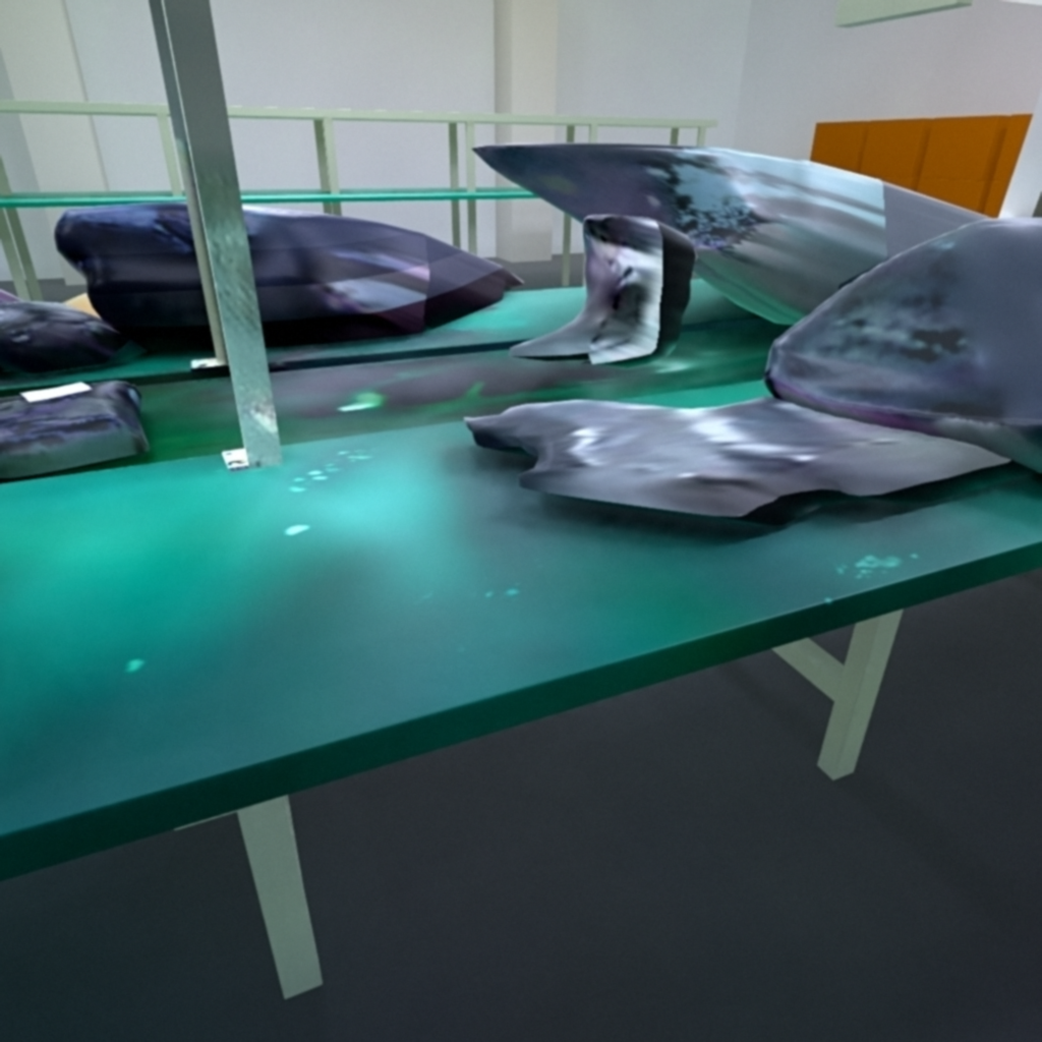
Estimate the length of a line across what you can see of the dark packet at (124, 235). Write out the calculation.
Real size ≈ 6.7 cm
Opposite edges: (123, 204), (125, 254)
Apparent size = √((125 − 123)² + (254 − 204)²) = 50 px
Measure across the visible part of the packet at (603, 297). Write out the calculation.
Real size ≈ 18.3 cm
Opposite edges: (595, 364), (615, 214)
Apparent size = √((615 − 595)² + (364 − 214)²) = 151 px
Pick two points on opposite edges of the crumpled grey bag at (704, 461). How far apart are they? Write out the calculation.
Real size ≈ 39.9 cm
Opposite edges: (535, 465), (1000, 456)
Apparent size = √((1000 − 535)² + (465 − 456)²) = 465 px
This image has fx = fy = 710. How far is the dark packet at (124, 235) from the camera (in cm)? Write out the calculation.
Distance = focal length × real size / apparent size = 710 × 6.7 / 50 = 95.1 cm
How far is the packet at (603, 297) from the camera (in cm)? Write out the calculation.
Distance = focal length × real size / apparent size = 710 × 18.3 / 151 = 86.0 cm
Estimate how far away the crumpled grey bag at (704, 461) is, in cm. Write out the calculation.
Distance = focal length × real size / apparent size = 710 × 39.9 / 465 = 60.9 cm
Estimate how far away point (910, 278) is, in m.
0.73
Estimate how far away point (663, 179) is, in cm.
95.3
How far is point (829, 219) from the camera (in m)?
1.06
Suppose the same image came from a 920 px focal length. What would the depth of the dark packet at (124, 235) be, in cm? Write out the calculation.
Distance = focal length × real size / apparent size = 920 × 6.7 / 50 = 123.3 cm
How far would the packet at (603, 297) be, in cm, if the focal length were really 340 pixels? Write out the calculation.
Distance = focal length × real size / apparent size = 340 × 18.3 / 151 = 41.2 cm
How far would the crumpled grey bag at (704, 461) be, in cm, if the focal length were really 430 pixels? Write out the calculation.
Distance = focal length × real size / apparent size = 430 × 39.9 / 465 = 36.9 cm
